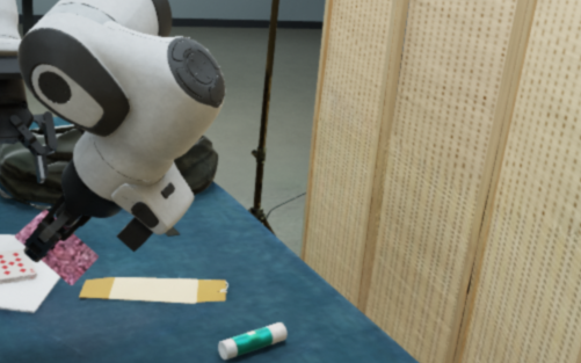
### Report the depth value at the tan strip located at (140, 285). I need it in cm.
about 111 cm

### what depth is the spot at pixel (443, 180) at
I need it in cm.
about 170 cm

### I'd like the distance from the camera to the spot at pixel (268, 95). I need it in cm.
about 219 cm

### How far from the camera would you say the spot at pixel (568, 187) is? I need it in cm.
about 118 cm

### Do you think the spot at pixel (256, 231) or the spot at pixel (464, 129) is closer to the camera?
the spot at pixel (256, 231)

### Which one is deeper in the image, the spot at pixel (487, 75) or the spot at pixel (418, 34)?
the spot at pixel (418, 34)

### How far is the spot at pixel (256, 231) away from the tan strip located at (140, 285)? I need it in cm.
about 29 cm

